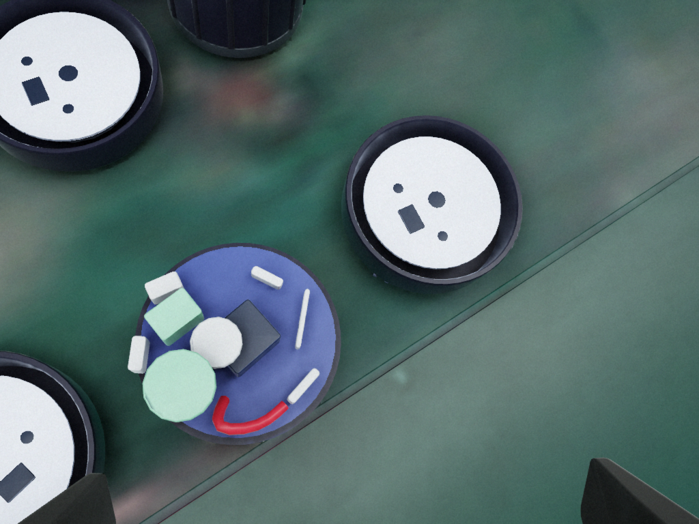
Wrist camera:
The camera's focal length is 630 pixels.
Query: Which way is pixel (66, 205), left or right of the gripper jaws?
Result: left
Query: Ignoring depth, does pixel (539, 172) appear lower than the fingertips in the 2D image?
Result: no
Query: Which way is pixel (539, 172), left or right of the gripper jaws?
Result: right
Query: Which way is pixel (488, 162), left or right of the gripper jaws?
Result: right
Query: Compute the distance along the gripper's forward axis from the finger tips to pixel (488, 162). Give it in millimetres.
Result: 151 mm
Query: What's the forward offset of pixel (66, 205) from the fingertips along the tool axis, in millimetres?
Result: 129 mm
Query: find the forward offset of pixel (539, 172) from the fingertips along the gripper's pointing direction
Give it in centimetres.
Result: 16.5 cm
